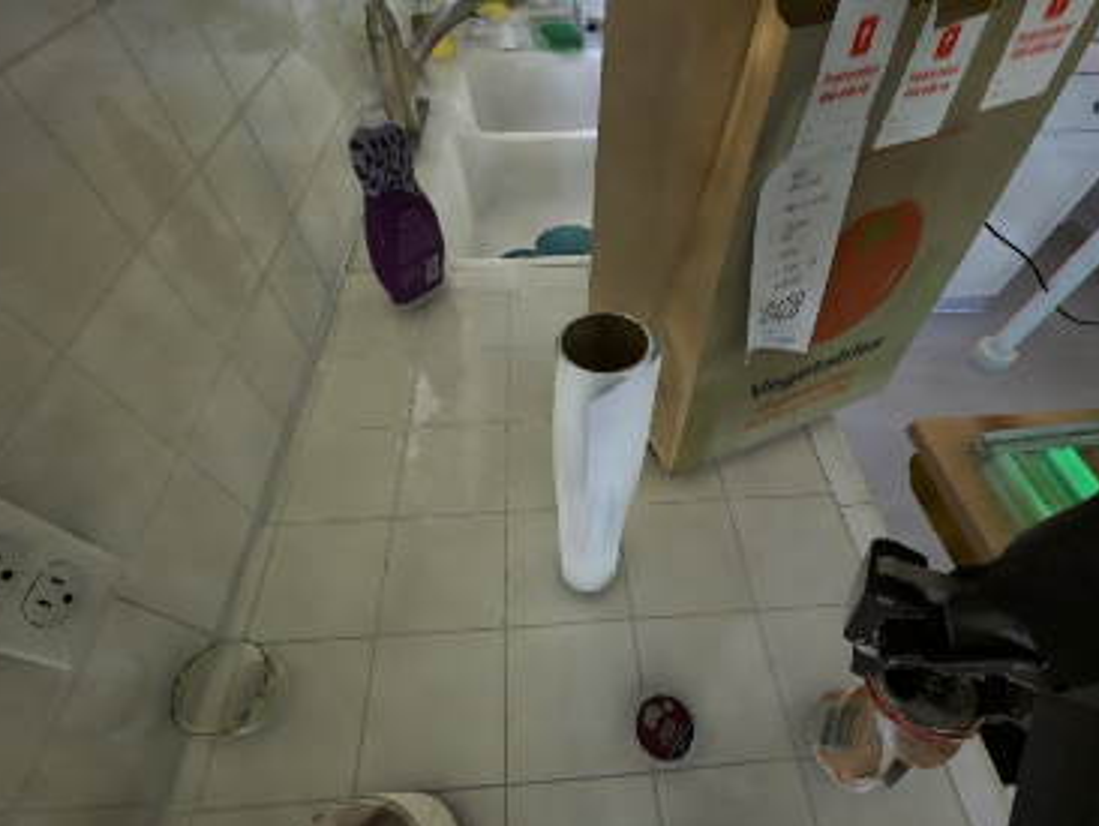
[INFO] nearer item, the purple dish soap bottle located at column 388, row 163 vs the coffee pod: the coffee pod
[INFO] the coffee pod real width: 49 mm
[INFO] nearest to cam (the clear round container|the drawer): the clear round container
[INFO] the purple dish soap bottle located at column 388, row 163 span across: 69 mm
